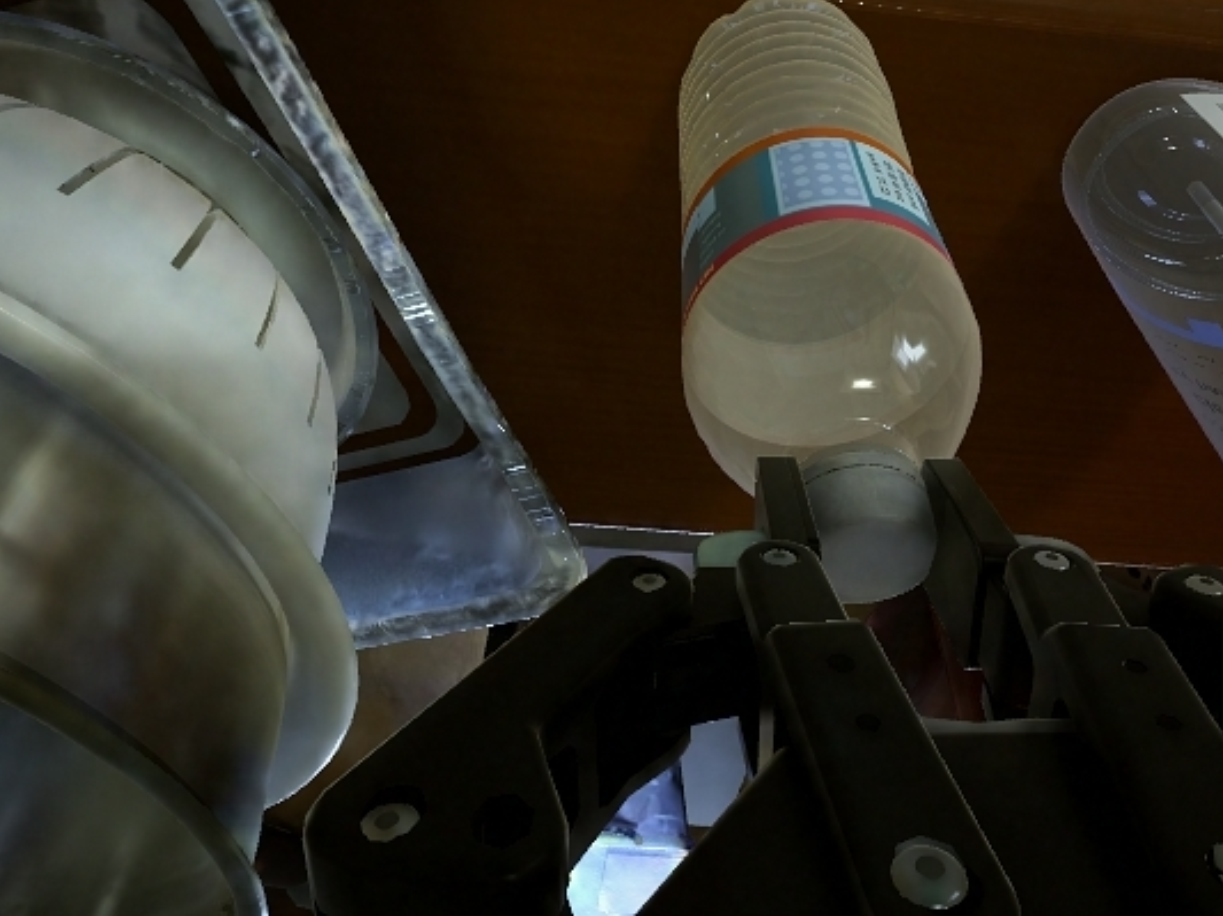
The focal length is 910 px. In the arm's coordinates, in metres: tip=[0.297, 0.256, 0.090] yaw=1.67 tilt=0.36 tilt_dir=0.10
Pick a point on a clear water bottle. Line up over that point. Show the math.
Clear water bottle: pixel (838, 239)
Going straight down, the gripper lands at: (809, 260)
Error right in the image ≈ -0.003 m
Error up in the image ≈ 0.033 m
Image right, in the arm's axes = (cos(yaw), sin(yaw)) = (cos(1.67), sin(1.67)) = (-0.099, 0.995)
Image up, in the arm's axes = (-sin(yaw), cos(yaw)) = (-0.995, -0.099)
Move = error right × image right + error up × image up = -0.003 × (-0.099, 0.995) + 0.033 × (-0.995, -0.099) = (-0.033, -0.006) m
Target = tip + move = (0.297, 0.256) + (-0.033, -0.006) = (0.264, 0.250) m
Distance to move = √((-0.033)² + (-0.006)²) = 0.034 m
Already lined up (within 0.02 m)? 0.034 ≥ 0.02, so no
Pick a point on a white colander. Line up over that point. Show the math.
White colander: pixel (173, 363)
Going straight down, the gripper lands at: (809, 260)
Error right in the image ≈ -0.157 m
Error up in the image ≈ -0.015 m
Image right, in the arm's axes = (cos(yaw), sin(yaw)) = (cos(1.67), sin(1.67)) = (-0.099, 0.995)
Image up, in the arm's axes = (-sin(yaw), cos(yaw)) = (-0.995, -0.099)
Move = error right × image right + error up × image up = -0.157 × (-0.099, 0.995) + (-0.015) × (-0.995, -0.099) = (0.030, -0.155) m
Target = tip + move = (0.297, 0.256) + (0.030, -0.155) = (0.327, 0.101) m
Distance to move = √(0.030² + (-0.155)²) = 0.158 m
Already lined up (within 0.02 m)? 0.158 ≥ 0.02, so no
